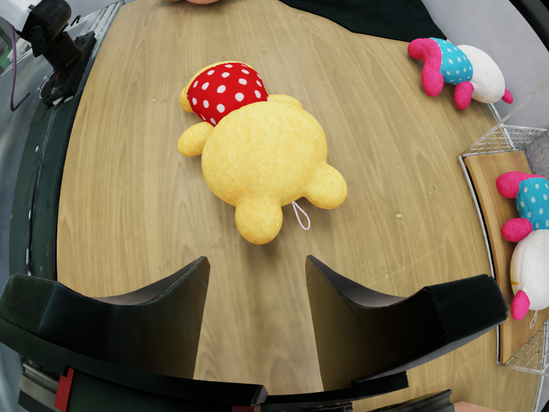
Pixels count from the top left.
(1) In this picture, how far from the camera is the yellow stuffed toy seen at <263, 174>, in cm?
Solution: About 16.8cm.
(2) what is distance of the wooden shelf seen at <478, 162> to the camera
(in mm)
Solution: About 241mm.
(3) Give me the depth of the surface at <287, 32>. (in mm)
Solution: About 318mm.
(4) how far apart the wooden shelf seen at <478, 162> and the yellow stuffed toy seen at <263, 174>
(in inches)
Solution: About 11.5in.
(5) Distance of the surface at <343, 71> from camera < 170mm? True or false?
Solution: False.
